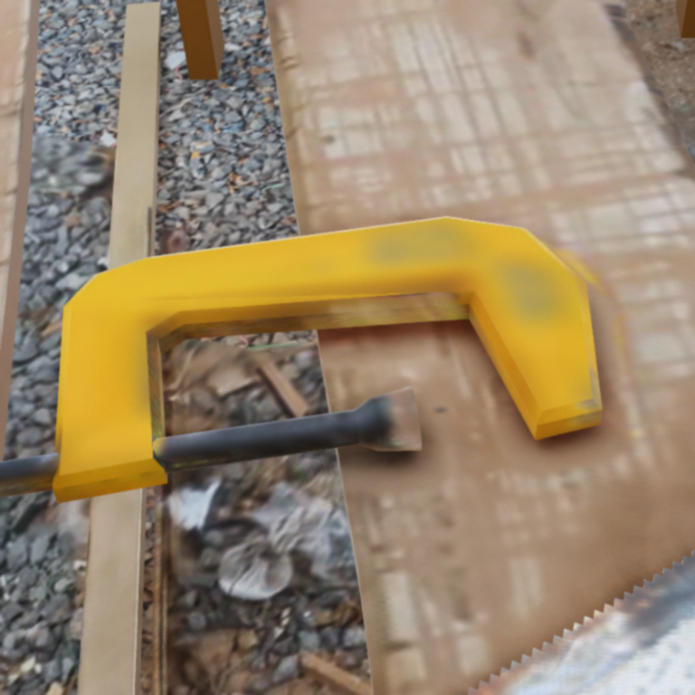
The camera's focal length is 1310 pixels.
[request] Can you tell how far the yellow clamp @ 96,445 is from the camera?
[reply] 42.9 cm
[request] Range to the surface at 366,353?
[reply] 47.5 cm
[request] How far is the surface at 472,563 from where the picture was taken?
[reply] 41.0 cm
